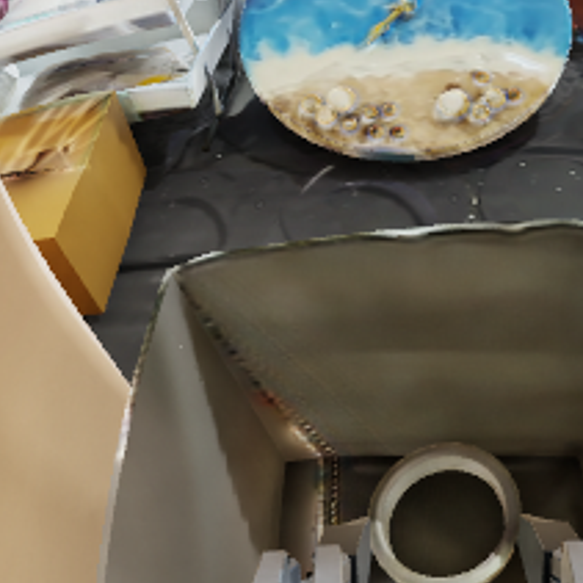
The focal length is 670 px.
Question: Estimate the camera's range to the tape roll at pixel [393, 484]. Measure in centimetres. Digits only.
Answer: 21.5

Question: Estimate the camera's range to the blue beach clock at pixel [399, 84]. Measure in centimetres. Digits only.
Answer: 36.6

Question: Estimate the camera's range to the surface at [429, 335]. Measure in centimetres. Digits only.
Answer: 19.8

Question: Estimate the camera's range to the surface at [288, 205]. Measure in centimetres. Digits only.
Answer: 36.4

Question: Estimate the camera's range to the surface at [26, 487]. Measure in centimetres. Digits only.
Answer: 14.1

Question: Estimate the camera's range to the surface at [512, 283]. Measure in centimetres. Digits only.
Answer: 18.1

